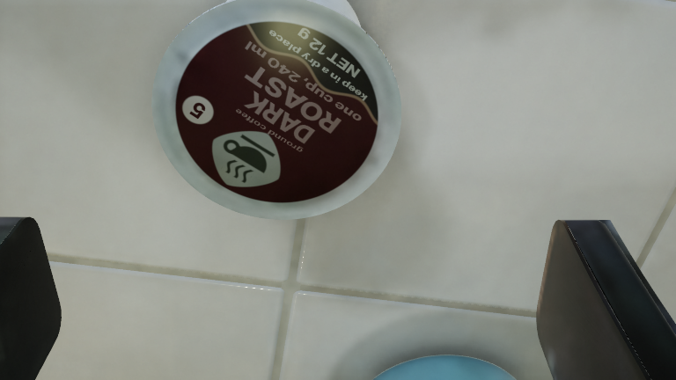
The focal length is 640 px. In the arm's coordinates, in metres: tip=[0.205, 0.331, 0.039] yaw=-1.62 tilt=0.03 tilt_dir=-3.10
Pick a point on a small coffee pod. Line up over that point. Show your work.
Small coffee pod: pixel (314, 83)
Where the gripper would land: (305, 136)
Gap right in the image ≈ 0.002 m
Gap up in the image ≈ 0.012 m
Image right, in the arm's axes = (cos(yaw), sin(yaw)) = (cos(-1.62), sin(-1.62)) = (-0.049, -0.999)
Image up, in the arm's axes = (-sin(yaw), cos(yaw)) = (0.999, -0.049)
Move = gap right * image right + gap up * image up = 0.002 * (-0.049, -0.999) + 0.012 * (0.999, -0.049) = (0.012, -0.003) m
Target = tip + move = (0.205, 0.331) + (0.012, -0.003) = (0.217, 0.328) m
Distance to move = sqrt(0.012^2 + (-0.003)^2) = 0.012 m
Lined up before the move (within 0.02 m)? 0.012 < 0.02, so yes
